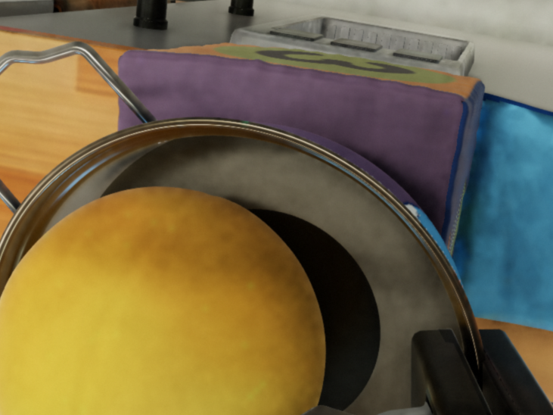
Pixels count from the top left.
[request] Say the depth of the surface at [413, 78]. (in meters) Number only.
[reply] 0.217
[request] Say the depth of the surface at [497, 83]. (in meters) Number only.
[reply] 0.439
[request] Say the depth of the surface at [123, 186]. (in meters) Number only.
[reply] 0.190
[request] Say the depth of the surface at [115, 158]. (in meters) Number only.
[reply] 0.165
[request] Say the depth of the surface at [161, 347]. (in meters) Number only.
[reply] 0.136
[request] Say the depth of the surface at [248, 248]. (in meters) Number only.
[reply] 0.150
